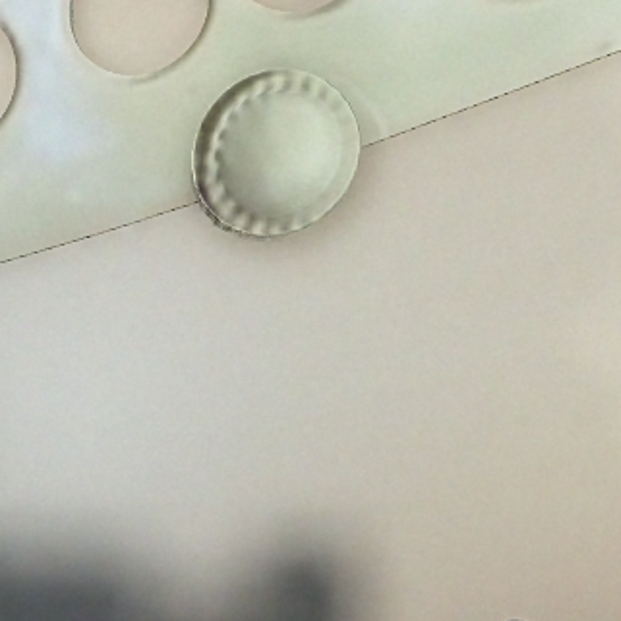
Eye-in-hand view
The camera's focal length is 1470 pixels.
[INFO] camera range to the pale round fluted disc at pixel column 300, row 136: 15.1in
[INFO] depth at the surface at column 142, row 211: 15.8in
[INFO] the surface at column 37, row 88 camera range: 16.3in
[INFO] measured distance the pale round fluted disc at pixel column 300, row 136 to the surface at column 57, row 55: 3.2in
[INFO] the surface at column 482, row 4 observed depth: 15.4in
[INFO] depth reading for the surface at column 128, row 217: 15.8in
